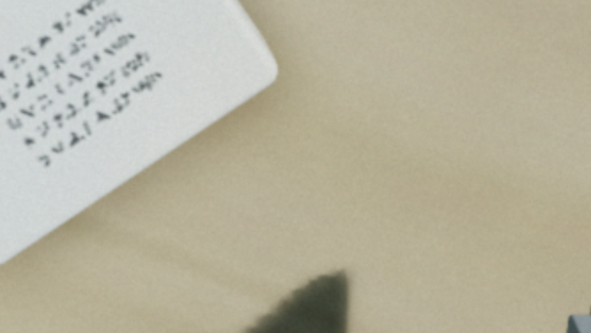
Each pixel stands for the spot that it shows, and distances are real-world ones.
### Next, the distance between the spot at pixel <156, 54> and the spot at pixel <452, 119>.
Around 6.0 cm

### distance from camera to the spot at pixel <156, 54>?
Around 21.8 cm

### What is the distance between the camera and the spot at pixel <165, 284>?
Around 25.1 cm

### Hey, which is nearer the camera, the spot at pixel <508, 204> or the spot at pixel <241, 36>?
The spot at pixel <241, 36>

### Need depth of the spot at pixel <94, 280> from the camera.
Around 24.8 cm

